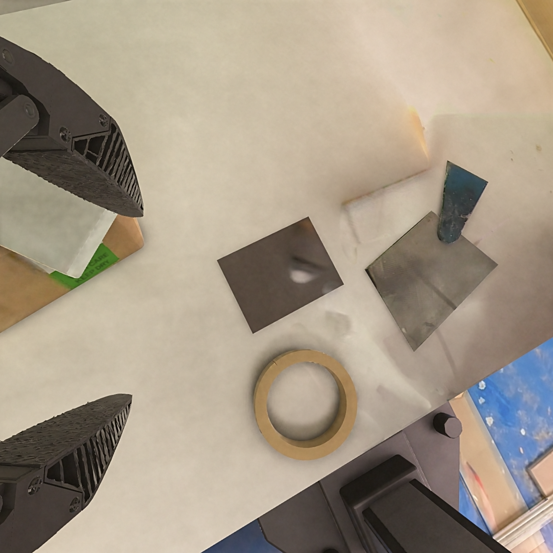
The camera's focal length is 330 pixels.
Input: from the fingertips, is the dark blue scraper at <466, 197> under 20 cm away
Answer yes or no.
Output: No
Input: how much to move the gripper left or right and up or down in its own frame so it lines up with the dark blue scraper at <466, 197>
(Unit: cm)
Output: The alignment correction needed for the dark blue scraper at <466, 197> in the tool frame is 28 cm to the right and 13 cm up.
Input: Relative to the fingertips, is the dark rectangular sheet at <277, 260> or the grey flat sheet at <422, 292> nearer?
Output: The dark rectangular sheet, it's closer.
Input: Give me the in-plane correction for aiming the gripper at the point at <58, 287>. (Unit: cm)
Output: Needs 13 cm to the left and 2 cm up to point at the point at <58, 287>.
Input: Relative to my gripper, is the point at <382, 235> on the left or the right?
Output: Should be right.
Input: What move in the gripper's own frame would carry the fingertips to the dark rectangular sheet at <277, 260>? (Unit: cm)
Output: In the end effector's own frame, reaching the dark rectangular sheet at <277, 260> takes a move of 6 cm to the right, 5 cm up and 15 cm forward.
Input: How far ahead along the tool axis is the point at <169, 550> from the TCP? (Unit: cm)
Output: Still 11 cm.
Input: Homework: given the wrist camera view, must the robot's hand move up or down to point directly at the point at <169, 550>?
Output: Should be down.
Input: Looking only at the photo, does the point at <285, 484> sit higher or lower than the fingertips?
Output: In the photo, the point at <285, 484> appears lower than the fingertips.
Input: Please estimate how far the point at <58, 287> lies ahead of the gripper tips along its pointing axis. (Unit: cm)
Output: It's 9 cm.
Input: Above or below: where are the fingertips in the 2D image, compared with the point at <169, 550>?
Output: The fingertips appear above the point at <169, 550> in the 2D image.
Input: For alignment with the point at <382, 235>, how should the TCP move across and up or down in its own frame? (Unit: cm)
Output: The in-plane displacement from the gripper axis to the point at <382, 235> amounts to 18 cm to the right and 8 cm up.
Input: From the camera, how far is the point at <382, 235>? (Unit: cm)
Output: 36 cm or so.
